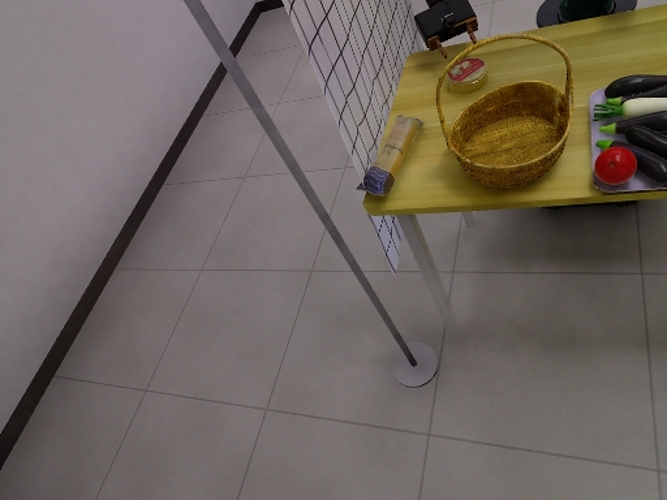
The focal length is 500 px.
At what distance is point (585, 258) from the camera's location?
170.1 cm

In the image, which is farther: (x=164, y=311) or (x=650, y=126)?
(x=164, y=311)

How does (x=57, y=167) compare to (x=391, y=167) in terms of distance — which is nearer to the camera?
(x=391, y=167)

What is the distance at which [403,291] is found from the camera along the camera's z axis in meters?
1.90

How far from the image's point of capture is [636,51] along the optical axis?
1.15 metres

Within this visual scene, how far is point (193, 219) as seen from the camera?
104.87 inches

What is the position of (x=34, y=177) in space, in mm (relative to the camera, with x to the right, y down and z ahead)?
(-1363, -330, 2291)

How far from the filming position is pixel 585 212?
5.919 ft

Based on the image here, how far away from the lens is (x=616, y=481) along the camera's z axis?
1306 millimetres

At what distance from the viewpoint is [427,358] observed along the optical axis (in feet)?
5.54

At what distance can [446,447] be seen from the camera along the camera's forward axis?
59.57 inches

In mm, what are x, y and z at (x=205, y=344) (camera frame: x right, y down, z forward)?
(-540, 398, 2116)

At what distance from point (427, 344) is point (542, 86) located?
95.0cm

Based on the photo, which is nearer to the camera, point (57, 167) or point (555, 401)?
point (555, 401)

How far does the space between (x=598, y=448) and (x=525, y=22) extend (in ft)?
6.95

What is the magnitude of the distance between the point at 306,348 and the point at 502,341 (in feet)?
2.33

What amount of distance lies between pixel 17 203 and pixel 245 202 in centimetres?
101.2
